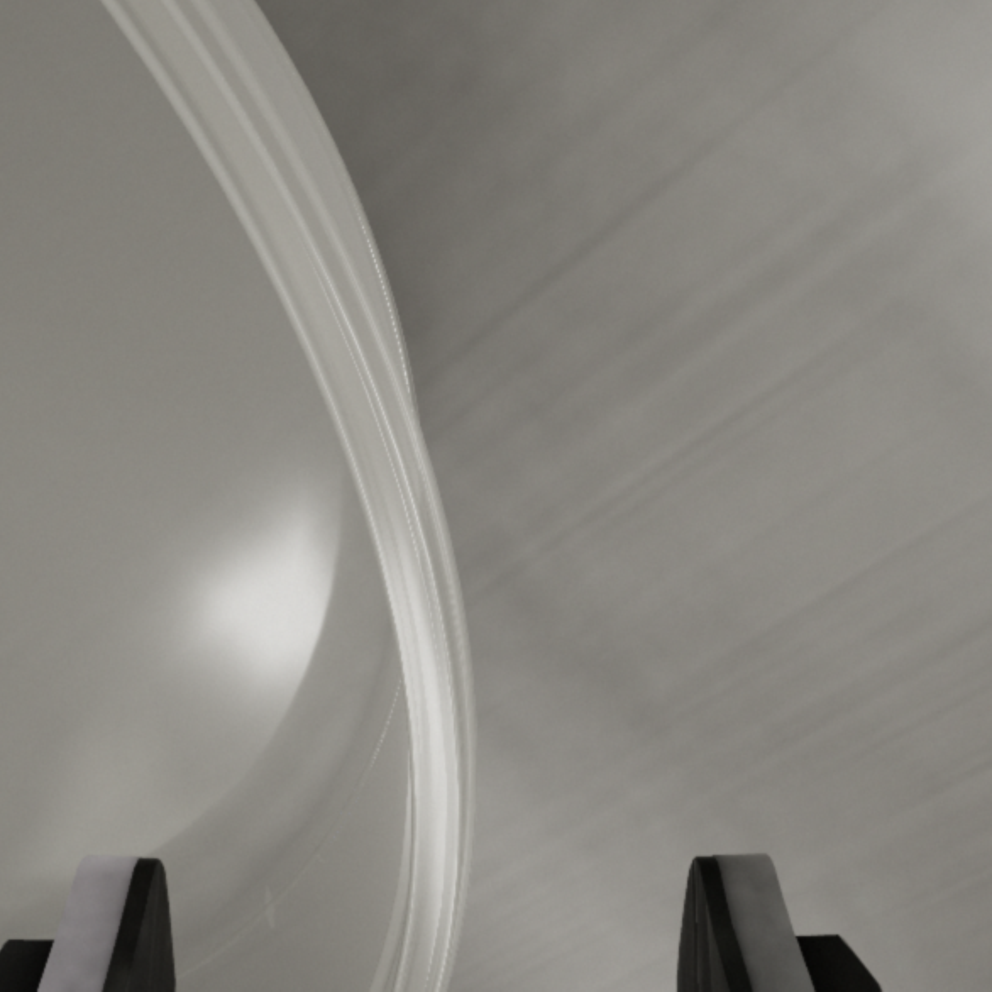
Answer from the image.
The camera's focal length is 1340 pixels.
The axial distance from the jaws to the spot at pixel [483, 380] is 65 mm.
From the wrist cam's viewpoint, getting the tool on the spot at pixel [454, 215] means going up.
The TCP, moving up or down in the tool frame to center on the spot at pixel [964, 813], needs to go 39 mm down.
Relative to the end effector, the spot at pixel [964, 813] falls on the right.
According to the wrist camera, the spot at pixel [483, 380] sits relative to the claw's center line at 21 mm up.
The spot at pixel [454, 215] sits 164 mm from the camera.
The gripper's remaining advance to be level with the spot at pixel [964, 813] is 51 mm.
